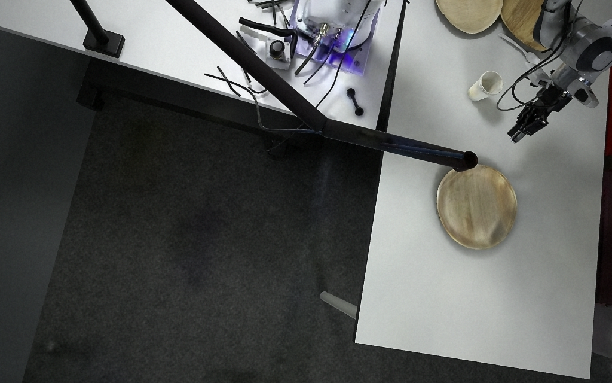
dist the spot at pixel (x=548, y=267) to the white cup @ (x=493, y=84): 2 feet
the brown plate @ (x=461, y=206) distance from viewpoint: 4 feet
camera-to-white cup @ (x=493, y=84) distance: 4 feet
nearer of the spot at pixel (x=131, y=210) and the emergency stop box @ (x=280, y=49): the emergency stop box @ (x=280, y=49)
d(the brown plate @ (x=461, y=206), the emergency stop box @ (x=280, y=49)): 2 feet
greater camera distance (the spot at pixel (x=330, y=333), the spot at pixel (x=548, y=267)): the spot at pixel (x=330, y=333)
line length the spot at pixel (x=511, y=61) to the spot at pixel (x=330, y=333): 4 feet
